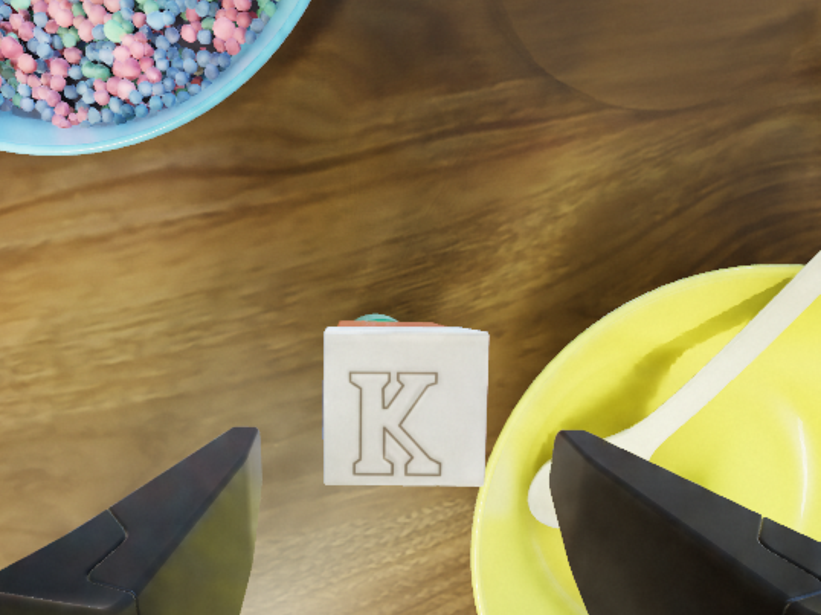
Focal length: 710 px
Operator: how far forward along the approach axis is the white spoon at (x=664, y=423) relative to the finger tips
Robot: It's 116mm.
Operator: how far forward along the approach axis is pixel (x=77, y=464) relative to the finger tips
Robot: It's 147mm.
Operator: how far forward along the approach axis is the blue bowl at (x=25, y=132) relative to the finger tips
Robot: It's 132mm.
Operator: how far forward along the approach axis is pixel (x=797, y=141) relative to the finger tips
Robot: It's 184mm.
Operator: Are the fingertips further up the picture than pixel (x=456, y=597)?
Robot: Yes.
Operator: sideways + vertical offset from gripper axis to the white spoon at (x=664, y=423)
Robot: In gripper coordinates, pointing the fingers straight at the white spoon at (x=664, y=423) calls for a shift of 98mm to the right and 52mm down.
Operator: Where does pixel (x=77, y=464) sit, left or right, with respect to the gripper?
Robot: Left for pixel (x=77, y=464).
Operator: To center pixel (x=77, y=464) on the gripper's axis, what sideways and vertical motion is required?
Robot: The sideways and vertical offset from the gripper's axis to pixel (x=77, y=464) is 116mm to the left and 88mm down.
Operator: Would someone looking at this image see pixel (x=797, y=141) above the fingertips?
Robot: Yes.
